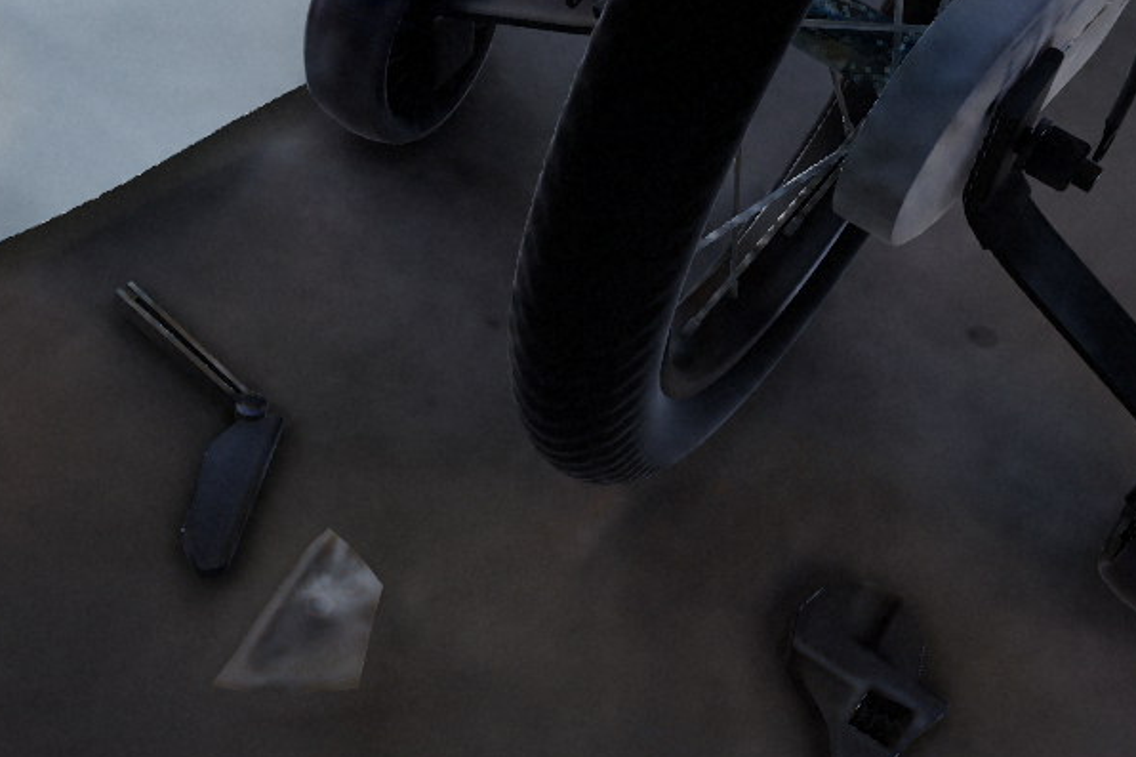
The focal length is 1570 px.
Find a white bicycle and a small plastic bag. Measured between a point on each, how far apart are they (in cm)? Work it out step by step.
White bicycle: pixel (913, 65), depth ≈ 46.5 cm
Small plastic bag: pixel (332, 622), depth ≈ 54.2 cm
Gap in the image plane ≈ 25.4 cm
Depth gap = 54.2 - 46.5 = 7.7 cm
Distance = √(gap in the image plane² + depth gap²) = √(25.4² + 7.7²) = 26.5 cm
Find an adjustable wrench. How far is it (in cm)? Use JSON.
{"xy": [877, 670], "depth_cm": 56.3}
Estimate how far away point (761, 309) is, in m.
0.604
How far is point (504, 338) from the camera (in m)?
0.642
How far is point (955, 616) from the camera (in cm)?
59.4
